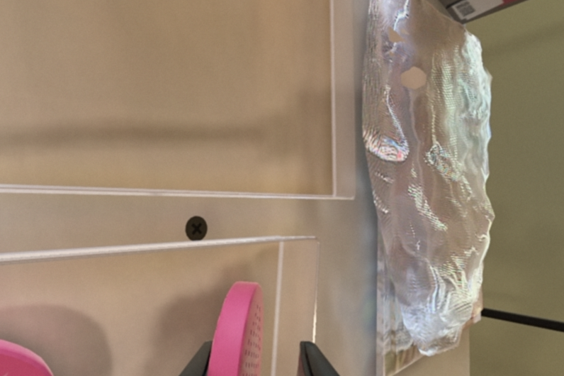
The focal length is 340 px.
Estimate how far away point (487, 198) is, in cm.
23.3
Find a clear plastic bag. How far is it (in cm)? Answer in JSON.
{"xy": [438, 267], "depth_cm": 18.2}
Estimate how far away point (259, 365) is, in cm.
10.8
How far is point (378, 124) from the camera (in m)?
0.16
